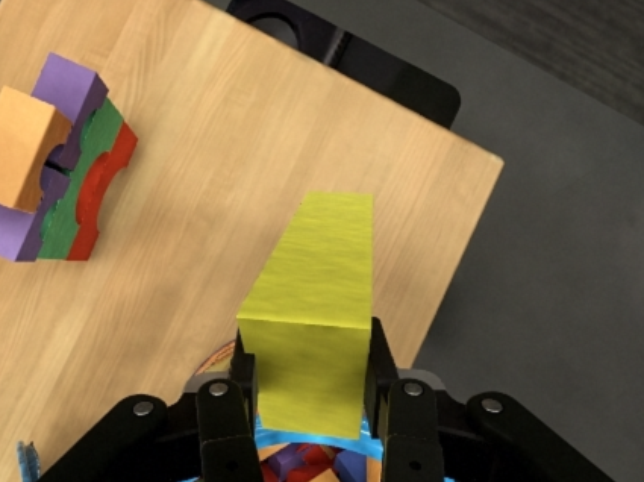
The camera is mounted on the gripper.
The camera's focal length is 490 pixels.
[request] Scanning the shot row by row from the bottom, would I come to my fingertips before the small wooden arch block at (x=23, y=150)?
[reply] Yes
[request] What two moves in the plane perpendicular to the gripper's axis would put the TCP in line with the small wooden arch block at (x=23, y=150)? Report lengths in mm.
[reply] Left by 184 mm, up by 30 mm
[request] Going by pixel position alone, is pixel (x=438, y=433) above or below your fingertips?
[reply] Below
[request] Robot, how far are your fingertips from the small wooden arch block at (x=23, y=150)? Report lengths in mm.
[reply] About 260 mm
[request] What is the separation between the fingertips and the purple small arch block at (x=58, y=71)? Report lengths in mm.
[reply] About 312 mm
